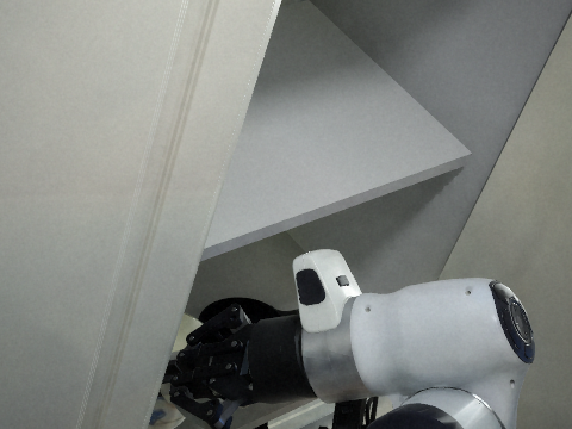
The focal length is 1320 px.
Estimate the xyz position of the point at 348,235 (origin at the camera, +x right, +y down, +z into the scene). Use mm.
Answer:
(69, 23, 1459)

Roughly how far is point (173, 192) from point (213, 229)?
0.637 ft

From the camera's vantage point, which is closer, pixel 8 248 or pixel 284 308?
pixel 8 248

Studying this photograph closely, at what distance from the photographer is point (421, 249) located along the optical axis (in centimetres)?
137.4

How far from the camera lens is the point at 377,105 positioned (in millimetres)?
1289

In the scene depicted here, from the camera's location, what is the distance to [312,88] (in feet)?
4.21

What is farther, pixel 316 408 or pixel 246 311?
pixel 316 408

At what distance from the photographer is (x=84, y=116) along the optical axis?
0.80 meters

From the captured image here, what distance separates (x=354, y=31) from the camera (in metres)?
1.35

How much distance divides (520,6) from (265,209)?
0.29 meters

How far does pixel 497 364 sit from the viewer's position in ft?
3.41

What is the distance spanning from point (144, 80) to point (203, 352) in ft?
1.37

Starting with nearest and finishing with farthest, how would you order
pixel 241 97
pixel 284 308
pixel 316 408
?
pixel 241 97
pixel 284 308
pixel 316 408

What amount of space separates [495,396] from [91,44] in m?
0.48

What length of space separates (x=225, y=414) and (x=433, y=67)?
1.301 ft

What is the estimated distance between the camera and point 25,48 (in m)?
0.73

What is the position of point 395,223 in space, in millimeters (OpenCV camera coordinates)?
(115, 9, 1393)

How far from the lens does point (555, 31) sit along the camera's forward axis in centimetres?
115.4

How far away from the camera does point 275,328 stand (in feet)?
3.69

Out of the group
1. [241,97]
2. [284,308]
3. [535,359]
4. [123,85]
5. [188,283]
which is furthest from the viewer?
[284,308]

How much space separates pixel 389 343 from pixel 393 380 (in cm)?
3.5

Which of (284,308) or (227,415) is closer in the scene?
(227,415)

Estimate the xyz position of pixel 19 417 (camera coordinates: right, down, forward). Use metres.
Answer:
(-0.204, 0.156, 1.005)
